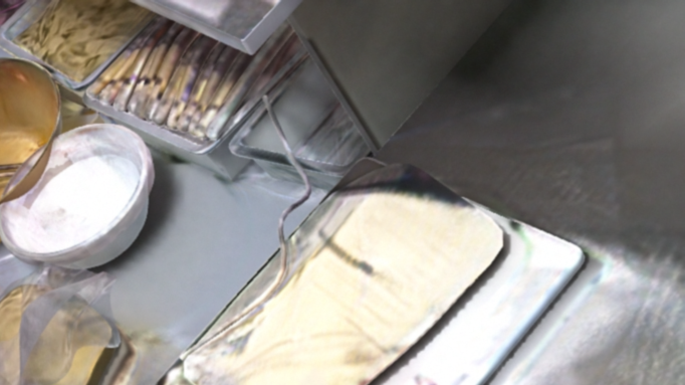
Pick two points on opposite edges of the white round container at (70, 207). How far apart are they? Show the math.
Physical size ≈ 16.6 cm
Edges: (25, 263), (133, 131)
Size in pixels = √((133 - 25)² + (263 - 131)²) = 171 px
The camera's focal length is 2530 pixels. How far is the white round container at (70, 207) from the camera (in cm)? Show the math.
Distance = focal length × physical size / size in pixels = 2530 × 16.6 / 171 = 245.6 cm
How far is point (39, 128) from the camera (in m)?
2.589
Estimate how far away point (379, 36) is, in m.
2.209
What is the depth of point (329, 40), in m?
2.173
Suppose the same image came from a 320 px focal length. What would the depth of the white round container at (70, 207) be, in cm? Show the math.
Distance = focal length × physical size / size in pixels = 320 × 16.6 / 171 = 31.1 cm
